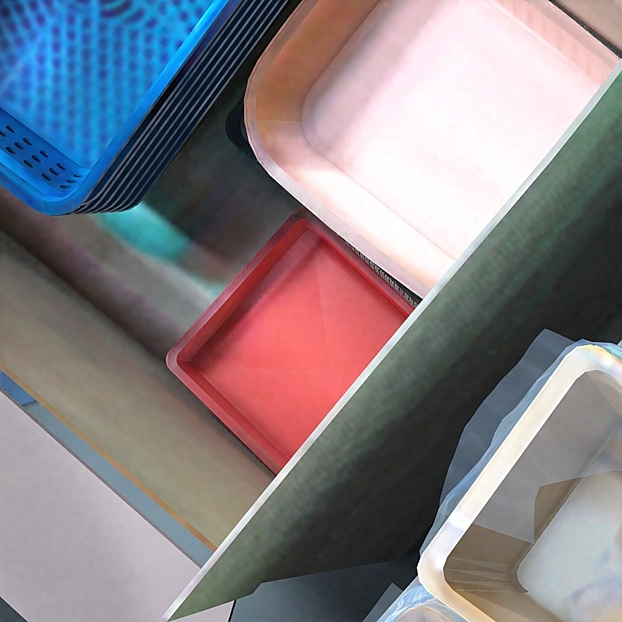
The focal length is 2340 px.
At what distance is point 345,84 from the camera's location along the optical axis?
195.3cm

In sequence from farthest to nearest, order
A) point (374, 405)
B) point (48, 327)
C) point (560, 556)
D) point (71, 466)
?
1. point (48, 327)
2. point (71, 466)
3. point (374, 405)
4. point (560, 556)

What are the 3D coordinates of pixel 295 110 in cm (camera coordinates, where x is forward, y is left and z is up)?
(195.1, 1.3, 16.7)

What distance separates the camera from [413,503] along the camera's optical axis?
1850 mm

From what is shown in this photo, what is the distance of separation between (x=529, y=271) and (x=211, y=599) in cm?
29.3

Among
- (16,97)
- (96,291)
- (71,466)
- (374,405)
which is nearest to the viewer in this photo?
(374,405)

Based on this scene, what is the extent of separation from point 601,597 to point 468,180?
0.855 meters

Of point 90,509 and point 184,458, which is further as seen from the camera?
point 184,458

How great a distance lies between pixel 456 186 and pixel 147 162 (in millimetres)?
256

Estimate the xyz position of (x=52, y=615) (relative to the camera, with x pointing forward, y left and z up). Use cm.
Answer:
(159.2, 17.6, -20.7)

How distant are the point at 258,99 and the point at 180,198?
216mm

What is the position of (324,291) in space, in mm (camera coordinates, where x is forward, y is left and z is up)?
(1975, -11, 17)

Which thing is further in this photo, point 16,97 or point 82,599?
point 16,97

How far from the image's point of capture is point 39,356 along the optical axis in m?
1.686

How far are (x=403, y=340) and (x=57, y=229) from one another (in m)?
0.881

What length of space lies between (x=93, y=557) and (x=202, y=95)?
1.652 ft

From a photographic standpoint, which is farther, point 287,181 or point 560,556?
point 287,181

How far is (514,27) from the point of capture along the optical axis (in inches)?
75.22

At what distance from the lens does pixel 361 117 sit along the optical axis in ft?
6.389

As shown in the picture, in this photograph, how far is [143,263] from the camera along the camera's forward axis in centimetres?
210.4

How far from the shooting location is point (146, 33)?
1922 millimetres

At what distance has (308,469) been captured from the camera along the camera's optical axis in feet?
4.402

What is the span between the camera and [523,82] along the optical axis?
6.264ft
